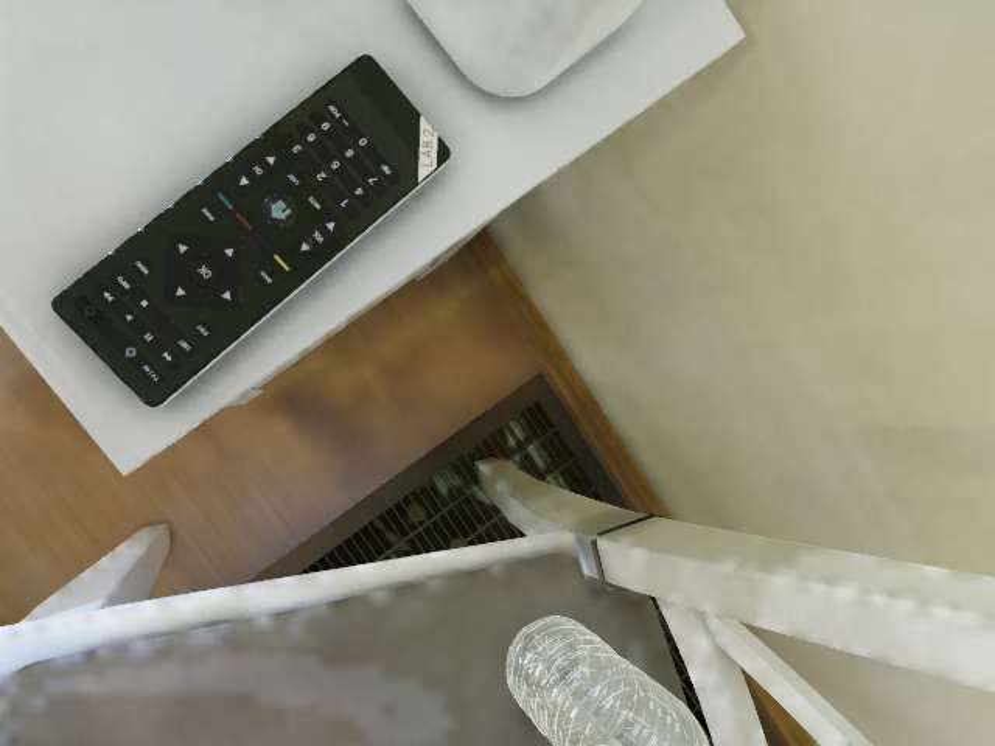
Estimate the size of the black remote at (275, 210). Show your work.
True size ≈ 15.9 cm
Endpoints: (100, 358), (408, 98)
Size in pixels = √((408 − 100)² + (358 − 98)²) = 403 px
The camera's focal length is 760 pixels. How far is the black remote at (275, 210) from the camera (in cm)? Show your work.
Distance from the camera = focal length × true size ÷ size in pixels = 760 × 15.9 ÷ 403 = 30.0 cm
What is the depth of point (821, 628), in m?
0.363
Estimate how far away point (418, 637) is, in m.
0.480
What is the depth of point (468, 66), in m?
0.331
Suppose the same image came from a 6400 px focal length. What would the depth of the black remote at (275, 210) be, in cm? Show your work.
Distance from the camera = focal length × true size ÷ size in pixels = 6400 × 15.9 ÷ 403 = 252.5 cm
